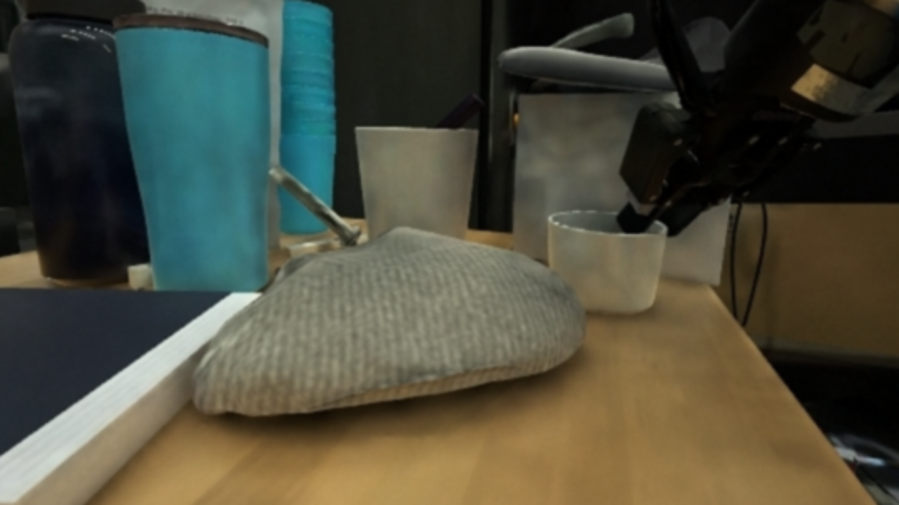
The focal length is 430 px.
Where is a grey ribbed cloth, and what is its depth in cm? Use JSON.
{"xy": [467, 315], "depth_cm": 18.9}
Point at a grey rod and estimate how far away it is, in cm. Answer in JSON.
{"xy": [336, 224], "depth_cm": 33.8}
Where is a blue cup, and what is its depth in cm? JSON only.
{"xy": [298, 127], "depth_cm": 45.5}
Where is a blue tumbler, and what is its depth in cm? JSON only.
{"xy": [206, 224], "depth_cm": 27.1}
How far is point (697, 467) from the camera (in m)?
0.153
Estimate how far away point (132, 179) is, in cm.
30.9
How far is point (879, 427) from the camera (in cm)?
81.1
